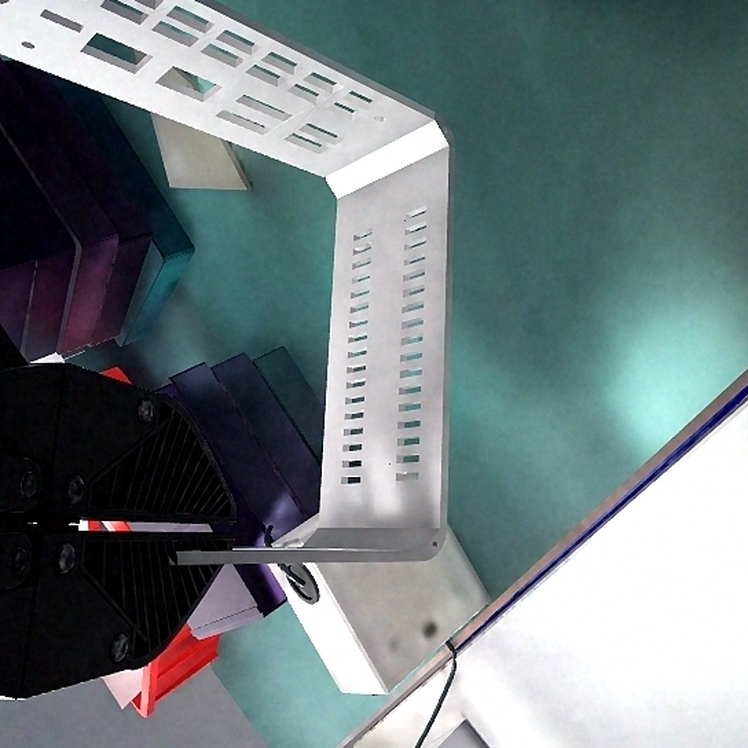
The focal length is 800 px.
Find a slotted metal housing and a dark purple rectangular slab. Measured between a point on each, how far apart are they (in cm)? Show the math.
Slotted metal housing: at (399, 139), depth ≈ 24.7 cm
Dark purple rectangular slab: at (268, 410), depth ≈ 44.5 cm
Offset in the image plane ≈ 13.4 cm
Depth offset = 44.5 - 24.7 = 19.8 cm
Total distance = √(offset in the image plane² + depth offset²) = √(13.4² + 19.8²) = 23.9 cm
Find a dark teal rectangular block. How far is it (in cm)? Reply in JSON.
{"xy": [146, 296], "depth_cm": 51.7}
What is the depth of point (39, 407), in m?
0.12
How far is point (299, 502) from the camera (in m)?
0.43
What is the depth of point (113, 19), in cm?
19.1
